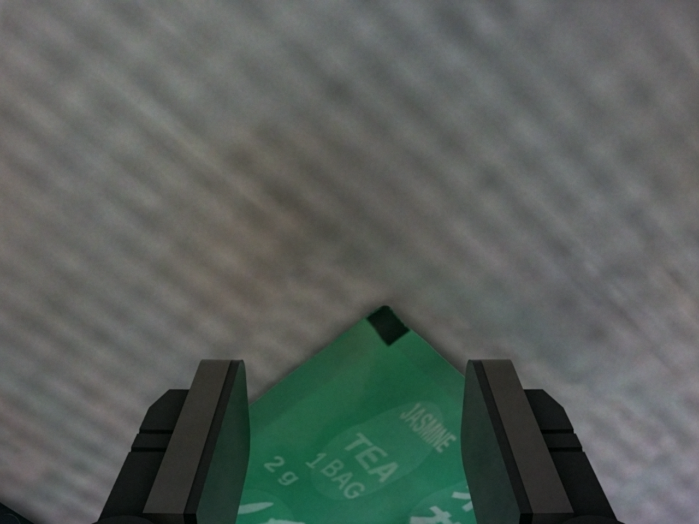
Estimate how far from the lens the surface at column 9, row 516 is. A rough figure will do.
19 centimetres
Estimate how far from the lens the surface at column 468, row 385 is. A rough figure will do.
12 centimetres
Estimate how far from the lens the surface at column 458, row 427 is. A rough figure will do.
17 centimetres
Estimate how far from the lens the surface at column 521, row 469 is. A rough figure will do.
9 centimetres
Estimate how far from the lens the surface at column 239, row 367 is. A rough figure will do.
11 centimetres
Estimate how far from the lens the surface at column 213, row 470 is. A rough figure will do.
10 centimetres
